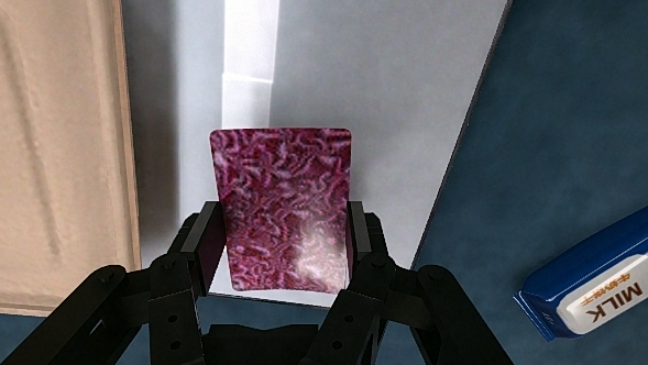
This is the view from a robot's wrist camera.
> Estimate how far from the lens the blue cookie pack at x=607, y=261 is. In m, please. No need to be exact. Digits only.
0.23
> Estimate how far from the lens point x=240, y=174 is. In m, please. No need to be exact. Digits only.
0.16
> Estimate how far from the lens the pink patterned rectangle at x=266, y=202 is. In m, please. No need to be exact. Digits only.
0.17
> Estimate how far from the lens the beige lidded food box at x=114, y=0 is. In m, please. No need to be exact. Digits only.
0.13
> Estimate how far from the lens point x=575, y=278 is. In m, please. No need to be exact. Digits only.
0.23
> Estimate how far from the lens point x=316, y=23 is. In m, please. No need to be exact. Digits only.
0.18
